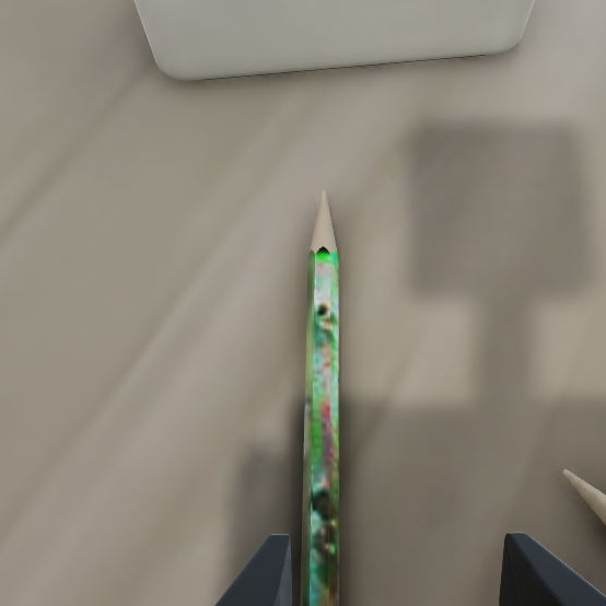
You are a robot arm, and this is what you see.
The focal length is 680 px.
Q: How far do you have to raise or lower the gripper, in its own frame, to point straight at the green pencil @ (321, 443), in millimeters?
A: It's 11 mm down in the gripper's frame.
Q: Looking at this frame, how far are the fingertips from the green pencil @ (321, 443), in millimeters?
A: Something like 51 mm.
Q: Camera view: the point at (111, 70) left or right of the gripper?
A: Confirmed: left.
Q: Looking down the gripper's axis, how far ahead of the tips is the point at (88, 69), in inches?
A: Something like 5.2 in.
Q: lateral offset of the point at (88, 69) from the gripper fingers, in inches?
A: It's 3.3 in to the left.
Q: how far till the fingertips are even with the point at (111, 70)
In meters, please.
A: Around 0.131 m to go.
